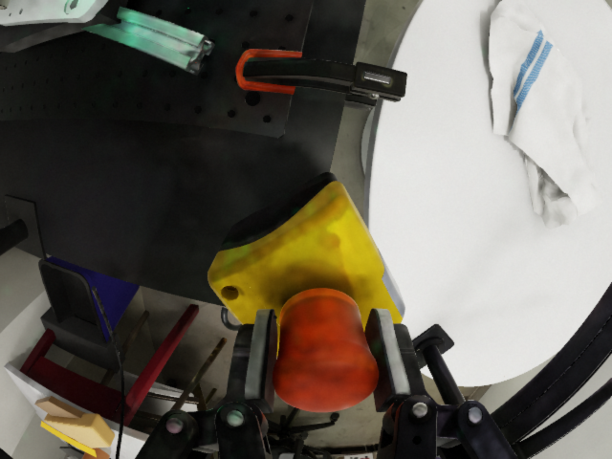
Query: Quick one: the spot at pixel (x=248, y=432) nearer the lens than the white towel near (x=527, y=93)?
a) Yes
b) No
Result: a
Query: What distance is the emergency stop box near (x=322, y=279) from the camera at?
a) 111 mm
b) 60 mm
c) 206 mm
d) 32 mm
Result: a
Query: What is the depth value of the spot at pixel (x=26, y=258)?
a) 1430 mm
b) 903 mm
Result: b
Query: Which is nearest the camera out of the spot at pixel (x=468, y=33) and the spot at pixel (x=337, y=23)?
a) the spot at pixel (x=337, y=23)
b) the spot at pixel (x=468, y=33)
Result: a
